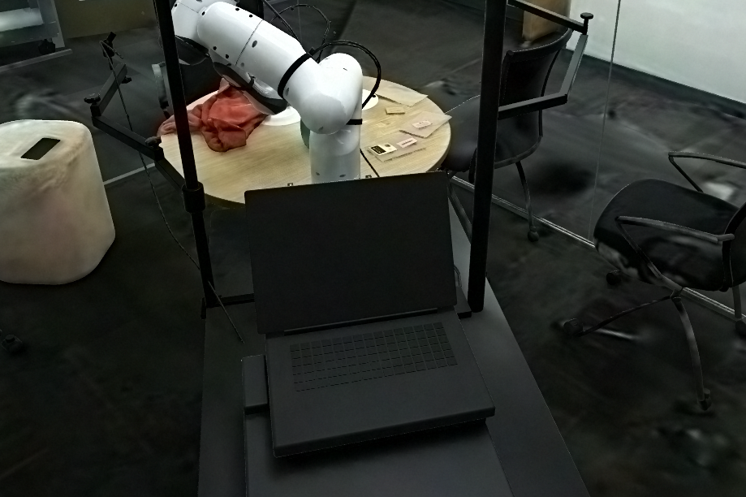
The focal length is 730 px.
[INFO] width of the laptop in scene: 1 foot
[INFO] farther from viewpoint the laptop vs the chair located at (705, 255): the chair
